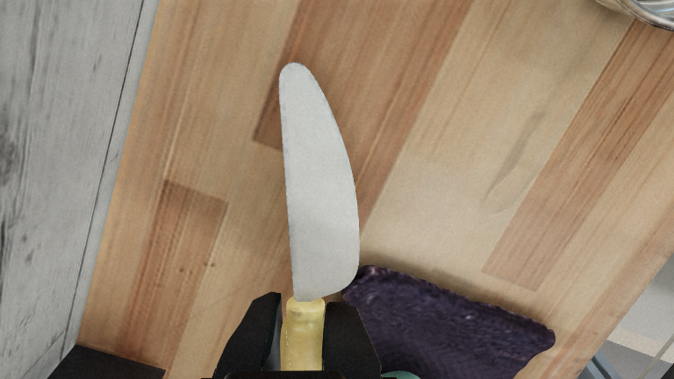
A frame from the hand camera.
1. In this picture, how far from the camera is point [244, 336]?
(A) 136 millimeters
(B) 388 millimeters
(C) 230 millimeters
(A)
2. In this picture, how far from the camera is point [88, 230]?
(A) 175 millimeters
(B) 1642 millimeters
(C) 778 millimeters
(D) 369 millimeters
(A)
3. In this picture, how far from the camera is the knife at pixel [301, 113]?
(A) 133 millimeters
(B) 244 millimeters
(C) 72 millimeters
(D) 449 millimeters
(A)
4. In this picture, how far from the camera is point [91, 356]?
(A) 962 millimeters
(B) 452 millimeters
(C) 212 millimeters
(C)
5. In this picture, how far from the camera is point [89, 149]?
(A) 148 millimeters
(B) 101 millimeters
(A)
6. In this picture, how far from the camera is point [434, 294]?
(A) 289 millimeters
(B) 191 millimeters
(B)
